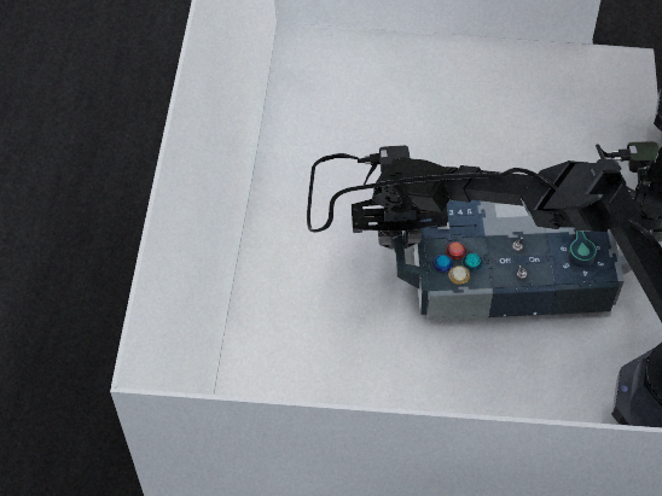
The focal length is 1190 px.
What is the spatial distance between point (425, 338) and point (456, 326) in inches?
2.18

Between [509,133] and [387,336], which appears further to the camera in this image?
[509,133]

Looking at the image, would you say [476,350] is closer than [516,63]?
Yes

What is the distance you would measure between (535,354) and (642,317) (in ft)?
0.634

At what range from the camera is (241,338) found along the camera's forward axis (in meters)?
1.936

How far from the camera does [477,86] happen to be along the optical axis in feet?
7.365

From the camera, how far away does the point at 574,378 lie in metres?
1.894

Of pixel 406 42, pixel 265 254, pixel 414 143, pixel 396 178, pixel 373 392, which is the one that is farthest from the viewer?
pixel 406 42

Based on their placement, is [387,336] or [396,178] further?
[387,336]

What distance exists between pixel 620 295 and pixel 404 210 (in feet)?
1.415

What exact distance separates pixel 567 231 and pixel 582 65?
0.467m

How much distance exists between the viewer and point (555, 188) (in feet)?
5.107

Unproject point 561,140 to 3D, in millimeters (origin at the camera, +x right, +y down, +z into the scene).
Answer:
(418, -195, 2170)

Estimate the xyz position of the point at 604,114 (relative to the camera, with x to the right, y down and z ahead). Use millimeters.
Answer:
(505, -247, 2205)

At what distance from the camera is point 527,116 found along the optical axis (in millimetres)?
2203

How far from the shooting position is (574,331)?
1.943 m

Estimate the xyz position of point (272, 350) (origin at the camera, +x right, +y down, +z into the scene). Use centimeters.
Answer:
(-9.5, 16.6, 192.4)

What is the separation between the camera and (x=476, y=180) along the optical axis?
1648 millimetres

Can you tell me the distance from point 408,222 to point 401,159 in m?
0.139

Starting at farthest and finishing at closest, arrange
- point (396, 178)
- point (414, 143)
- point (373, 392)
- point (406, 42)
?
1. point (406, 42)
2. point (414, 143)
3. point (373, 392)
4. point (396, 178)

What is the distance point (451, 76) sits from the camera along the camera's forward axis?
2259mm

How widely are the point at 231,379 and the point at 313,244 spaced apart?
29.1 centimetres

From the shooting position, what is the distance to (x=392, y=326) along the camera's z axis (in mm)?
1949
